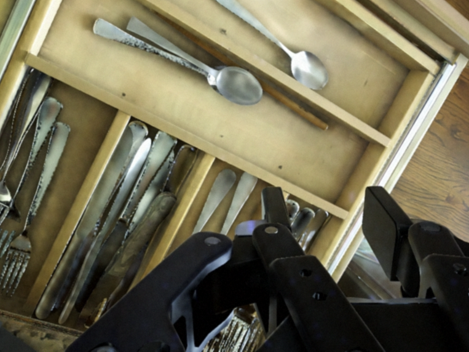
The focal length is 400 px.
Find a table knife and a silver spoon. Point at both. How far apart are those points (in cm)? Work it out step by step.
Table knife: at (91, 218), depth ≈ 41.0 cm
Silver spoon: at (232, 83), depth ≈ 40.7 cm
Difference in the image plane ≈ 20.2 cm
Depth difference = 41.0 - 40.7 = 0.3 cm
Distance = sqrt(difference in the image plane^2 + depth difference^2) = sqrt(20.2^2 + 0.3^2) = 20.2 cm
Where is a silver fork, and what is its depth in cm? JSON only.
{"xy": [58, 138], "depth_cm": 38.8}
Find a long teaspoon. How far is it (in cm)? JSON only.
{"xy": [105, 31], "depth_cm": 37.2}
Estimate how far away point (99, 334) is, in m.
0.082
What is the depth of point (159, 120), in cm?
37.9
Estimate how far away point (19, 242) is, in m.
0.397
